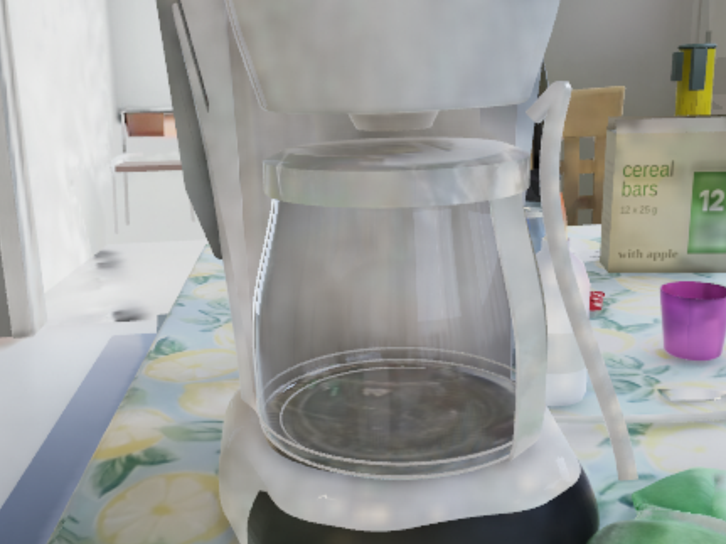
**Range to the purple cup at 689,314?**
Roughly 24.0 in from the viewpoint.

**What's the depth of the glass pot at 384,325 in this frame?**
Approximately 12.8 in.

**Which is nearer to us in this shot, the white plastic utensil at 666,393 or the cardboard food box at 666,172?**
The white plastic utensil is in front.

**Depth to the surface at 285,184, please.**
13.4 in from the camera.

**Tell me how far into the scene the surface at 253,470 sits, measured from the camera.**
14.9 in.

